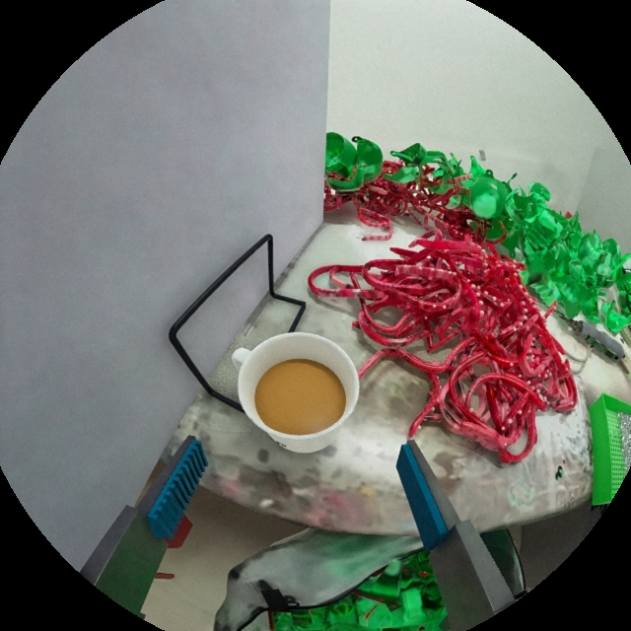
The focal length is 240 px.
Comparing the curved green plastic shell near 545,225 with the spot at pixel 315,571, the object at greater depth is the curved green plastic shell near 545,225.
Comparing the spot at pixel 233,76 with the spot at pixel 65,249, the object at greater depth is the spot at pixel 233,76.
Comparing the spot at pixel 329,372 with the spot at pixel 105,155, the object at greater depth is the spot at pixel 329,372.
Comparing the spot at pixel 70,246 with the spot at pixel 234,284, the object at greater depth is the spot at pixel 234,284.
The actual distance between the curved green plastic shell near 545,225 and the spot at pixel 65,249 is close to sixty-three centimetres.
